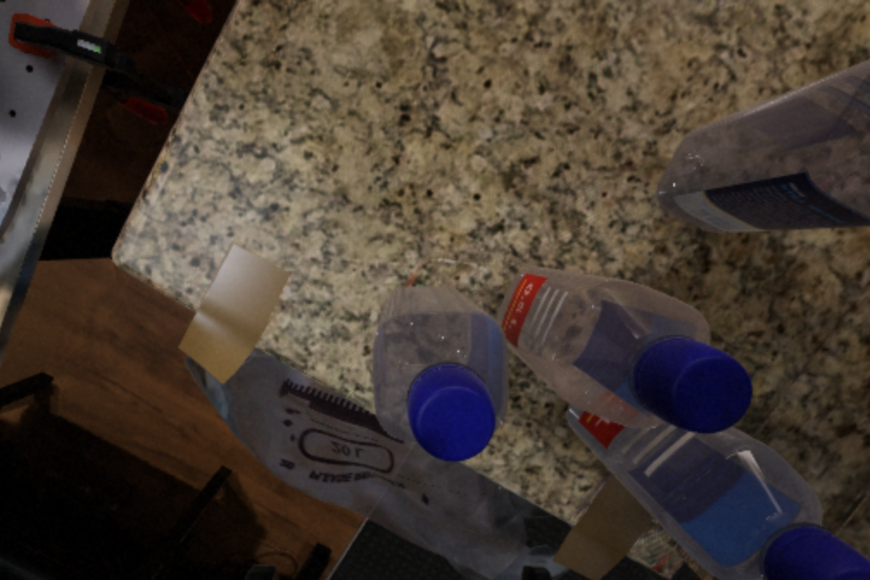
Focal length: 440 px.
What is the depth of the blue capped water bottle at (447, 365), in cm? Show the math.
Physical size ≈ 5.9 cm
Edge pixels: (372, 365), (509, 365)
Size in the image = 509 - 372 = 137 px
Depth = focal length × physical size / size in the image = 440 × 5.9 / 137 = 18.9 cm
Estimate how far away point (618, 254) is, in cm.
31.6
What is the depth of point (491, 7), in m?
0.295
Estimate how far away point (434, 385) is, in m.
0.149
